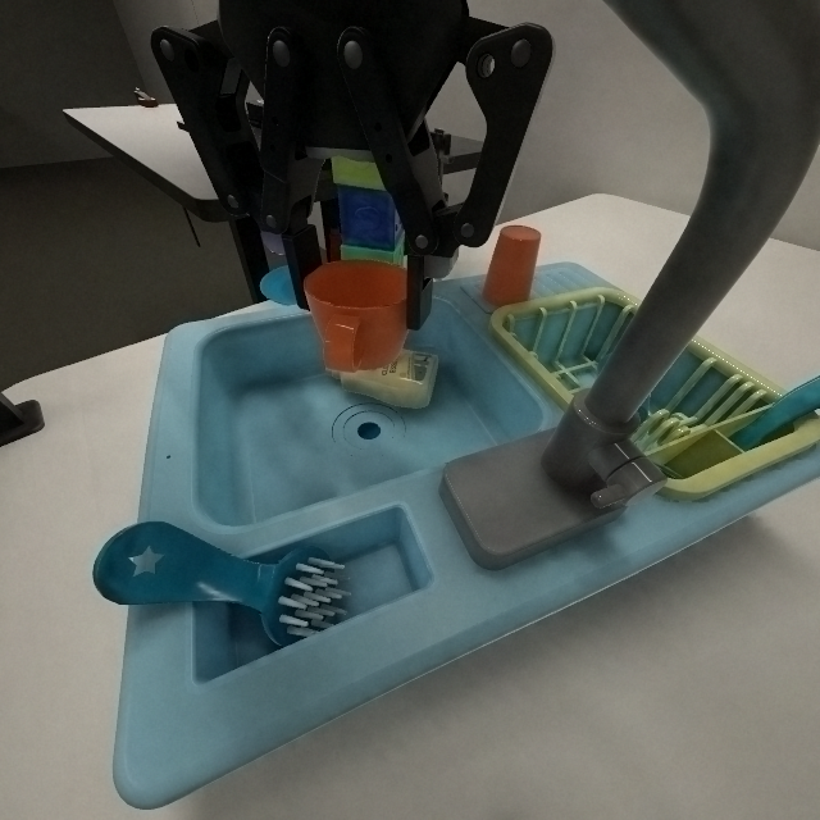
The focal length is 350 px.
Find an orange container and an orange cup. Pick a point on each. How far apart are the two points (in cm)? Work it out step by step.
Orange container: at (360, 291), depth ≈ 20.8 cm
Orange cup: at (497, 287), depth ≈ 28.3 cm
Offset across the image ≈ 10.4 cm
Depth offset = 28.3 - 20.8 = 7.5 cm
Distance = sqrt(offset across the image^2 + depth offset^2) = sqrt(10.4^2 + 7.5^2) = 12.8 cm
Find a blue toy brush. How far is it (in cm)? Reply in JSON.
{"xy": [286, 607], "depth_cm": 14.5}
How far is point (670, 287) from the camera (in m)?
0.098
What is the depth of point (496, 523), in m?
0.148
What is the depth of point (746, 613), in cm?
23.0
